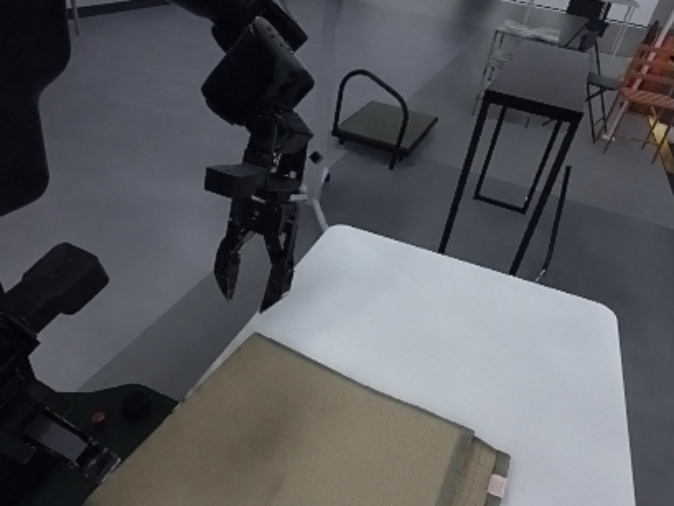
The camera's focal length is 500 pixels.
Input: How far are the surface at [346, 223] and the surface at [135, 215] from each other?
Options: 0.70 m | 1.06 m | 1.60 m | 2.41 m
Output: 1.06 m
Input: From the surface at [627, 452], how far is the surface at [234, 218]?
Options: 2.31 m | 0.64 m | 1.22 m | 0.34 m
Output: 0.64 m
Input: Please tell me the depth of the surface at [182, 226] as seen from the camera.
Options: 2.45 m | 6.95 m | 4.13 m
Output: 2.45 m
Input: Quick check: how far is the surface at [308, 379] from the surface at [182, 226]?
Options: 1.89 m | 3.62 m | 0.99 m | 6.93 m
Output: 1.89 m
Input: What's the depth of the surface at [534, 332] in this frame?
Options: 0.88 m | 0.52 m
Output: 0.88 m
